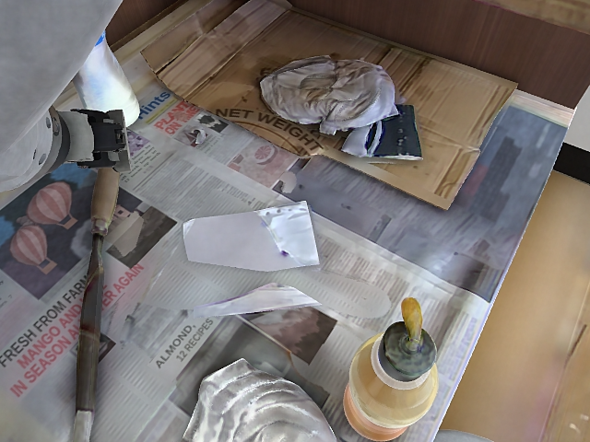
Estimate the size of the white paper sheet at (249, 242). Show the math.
Physical size: about 13.6 cm
Endpoints: (186, 253), (313, 232)
Apparent size = sqrt((313 - 186)^2 + (253 - 232)^2) = 129 px
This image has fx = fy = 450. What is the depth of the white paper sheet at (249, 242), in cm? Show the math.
Depth = focal length * physical size / apparent size = 450 * 13.6 / 129 = 47.4 cm
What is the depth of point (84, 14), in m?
0.137
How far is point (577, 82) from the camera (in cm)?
56.8
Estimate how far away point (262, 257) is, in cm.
46.8
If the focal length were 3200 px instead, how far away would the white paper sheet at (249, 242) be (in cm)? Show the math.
Depth = focal length * physical size / apparent size = 3200 * 13.6 / 129 = 337.4 cm
